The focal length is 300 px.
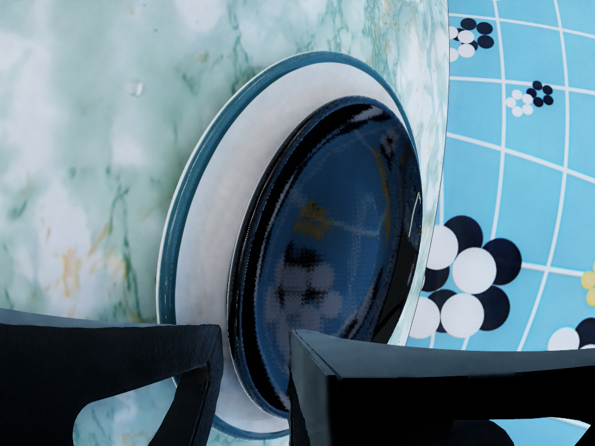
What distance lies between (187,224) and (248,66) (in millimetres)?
62

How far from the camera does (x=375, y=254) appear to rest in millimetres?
170

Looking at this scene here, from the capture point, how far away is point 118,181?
2.73 inches

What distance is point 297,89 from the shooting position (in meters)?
0.10

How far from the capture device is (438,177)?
292mm

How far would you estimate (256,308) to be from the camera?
3.88 inches

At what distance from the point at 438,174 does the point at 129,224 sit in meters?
0.30

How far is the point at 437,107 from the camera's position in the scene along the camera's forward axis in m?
0.26

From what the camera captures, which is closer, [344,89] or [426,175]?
[344,89]

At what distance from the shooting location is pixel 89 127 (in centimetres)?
6.0

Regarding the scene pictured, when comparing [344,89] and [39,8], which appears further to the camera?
[344,89]

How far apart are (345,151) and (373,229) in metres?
0.06

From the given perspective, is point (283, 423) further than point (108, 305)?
Yes

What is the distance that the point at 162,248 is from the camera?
63 mm

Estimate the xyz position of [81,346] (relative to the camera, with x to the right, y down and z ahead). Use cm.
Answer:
(-2.2, 1.3, 2.3)

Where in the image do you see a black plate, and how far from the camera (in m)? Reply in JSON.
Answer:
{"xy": [303, 248], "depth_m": 0.118}

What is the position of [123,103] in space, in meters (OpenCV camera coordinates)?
(-0.046, -0.032, 0.066)

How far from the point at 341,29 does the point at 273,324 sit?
14.3 cm
